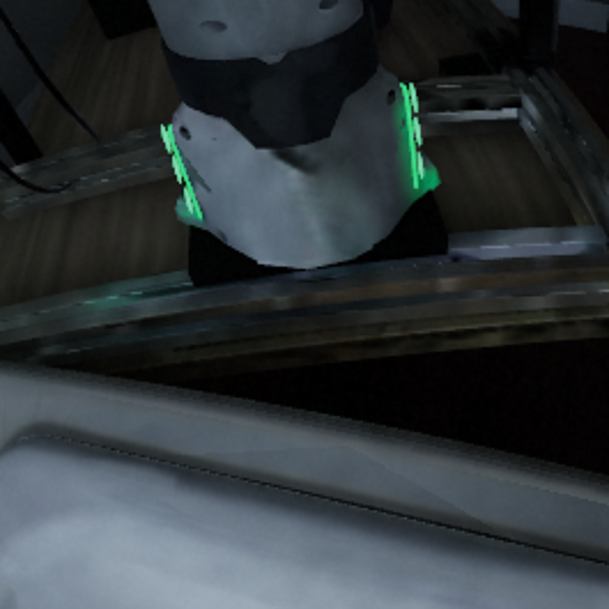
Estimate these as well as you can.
1. How far does the camera sit from pixel (228,79)? Tell me briefly.
The distance from the camera to pixel (228,79) is 27.3 centimetres.
2. Is pixel (150,529) at a shallower depth than pixel (554,237)?
Yes.
3. Distance of pixel (405,550) from the lens? Tell me briefly.
From the lens, pixel (405,550) is about 20.7 centimetres away.
4. pixel (70,187) further than 30 centimetres from cam
Yes.
